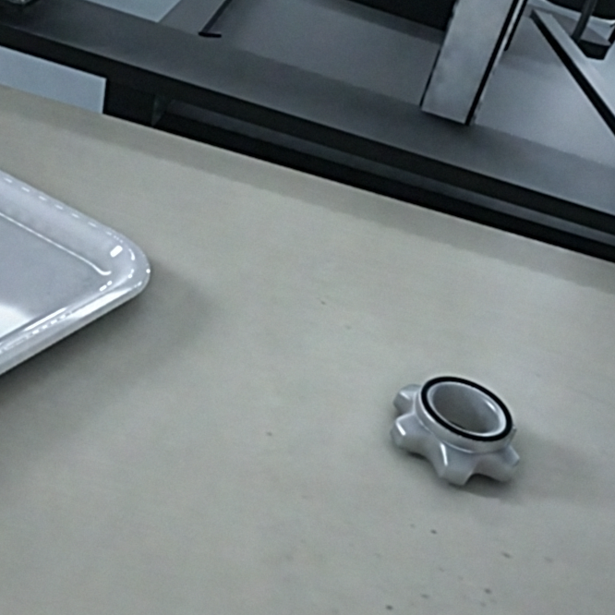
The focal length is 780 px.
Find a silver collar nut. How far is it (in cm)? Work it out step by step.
Pixel: (435, 435)
Edges: (390, 435), (515, 424)
Apparent span = sqrt((515 - 390)^2 + (435 - 424)^2) = 125 px
Real span ≈ 4.7 cm
Depth = focal length * real span / apparent span = 780 * 4.7 / 125 = 29.3 cm
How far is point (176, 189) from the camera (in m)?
0.404
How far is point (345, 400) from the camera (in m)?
0.304
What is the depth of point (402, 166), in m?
0.458
